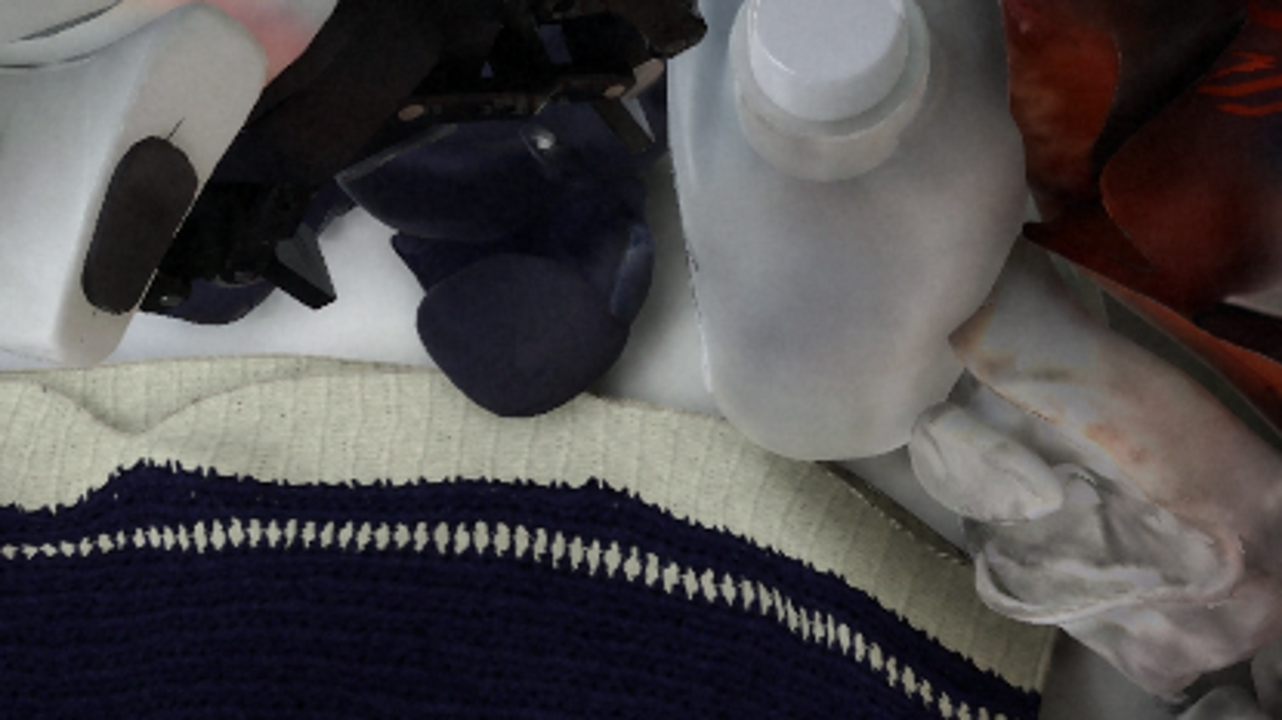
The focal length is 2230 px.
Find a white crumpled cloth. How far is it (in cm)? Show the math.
Position in the image: (1088, 468)
Edges: (958, 378), (1269, 642)
Apparent size = √((1269 − 958)² + (642 − 378)²) = 408 px
True size ≈ 13.6 cm
Depth = focal length × true size / apparent size = 2230 × 13.6 / 408 = 74.3 cm
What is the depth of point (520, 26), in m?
0.51
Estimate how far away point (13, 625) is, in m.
0.92
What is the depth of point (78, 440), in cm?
93.9
